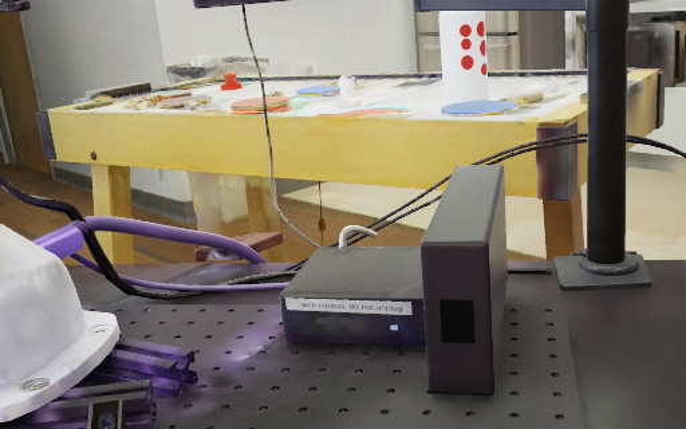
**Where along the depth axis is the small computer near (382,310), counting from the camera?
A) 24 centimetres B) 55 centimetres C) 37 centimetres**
B) 55 centimetres

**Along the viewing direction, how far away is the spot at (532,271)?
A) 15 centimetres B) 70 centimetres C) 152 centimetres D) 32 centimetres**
B) 70 centimetres

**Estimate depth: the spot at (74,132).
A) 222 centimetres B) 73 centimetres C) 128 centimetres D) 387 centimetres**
A) 222 centimetres

